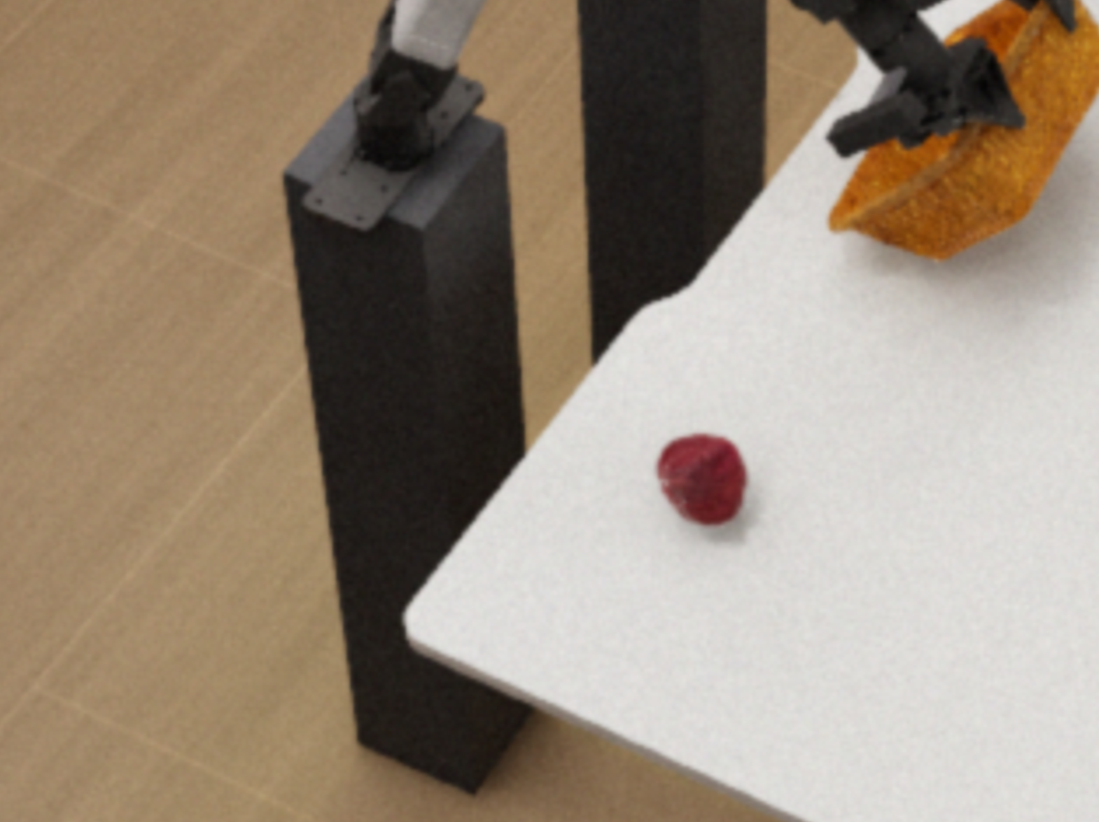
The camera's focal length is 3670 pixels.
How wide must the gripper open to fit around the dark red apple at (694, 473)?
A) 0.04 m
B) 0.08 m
B
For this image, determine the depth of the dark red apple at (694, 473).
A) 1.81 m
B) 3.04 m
B
